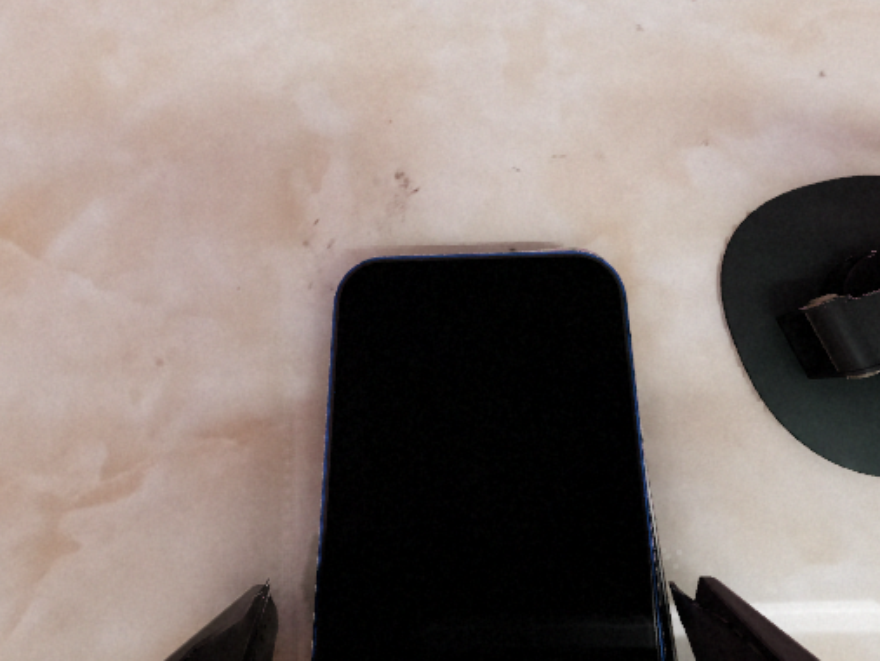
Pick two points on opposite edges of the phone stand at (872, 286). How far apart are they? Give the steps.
Actual span ≈ 8.6 cm
Opposite edges: (872, 176), (872, 476)
Apparent span = 476 − 176 = 300 px
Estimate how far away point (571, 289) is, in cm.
9.2
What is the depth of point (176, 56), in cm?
13.9
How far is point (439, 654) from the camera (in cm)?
7.7
